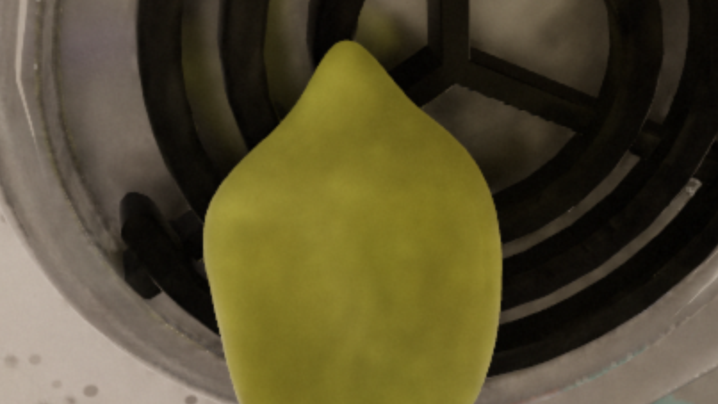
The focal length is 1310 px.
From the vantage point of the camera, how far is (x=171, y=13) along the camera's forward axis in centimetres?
16.5

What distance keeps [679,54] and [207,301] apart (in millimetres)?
79

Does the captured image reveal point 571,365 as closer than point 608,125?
No

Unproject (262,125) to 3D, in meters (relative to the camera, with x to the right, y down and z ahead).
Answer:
(-0.013, -0.010, 0.175)

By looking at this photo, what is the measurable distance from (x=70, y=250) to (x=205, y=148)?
2.6 centimetres

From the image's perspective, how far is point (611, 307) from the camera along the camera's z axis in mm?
202

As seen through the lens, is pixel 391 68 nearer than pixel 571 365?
Yes

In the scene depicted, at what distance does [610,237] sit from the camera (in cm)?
19.6

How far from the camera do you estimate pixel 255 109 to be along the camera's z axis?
174mm

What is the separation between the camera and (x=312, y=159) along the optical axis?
15.7cm

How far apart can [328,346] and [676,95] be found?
7.1 centimetres

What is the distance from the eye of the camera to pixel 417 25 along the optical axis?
0.19 m

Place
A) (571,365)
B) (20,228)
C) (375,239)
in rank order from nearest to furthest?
(375,239) < (20,228) < (571,365)

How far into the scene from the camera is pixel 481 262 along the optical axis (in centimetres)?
15.9

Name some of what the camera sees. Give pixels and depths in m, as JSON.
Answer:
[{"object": "yellow lemon", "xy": [332, 267], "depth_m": 0.151}]

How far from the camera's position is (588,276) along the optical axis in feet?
0.70

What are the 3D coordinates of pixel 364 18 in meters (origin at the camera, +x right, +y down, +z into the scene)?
(0.001, -0.026, 0.183)
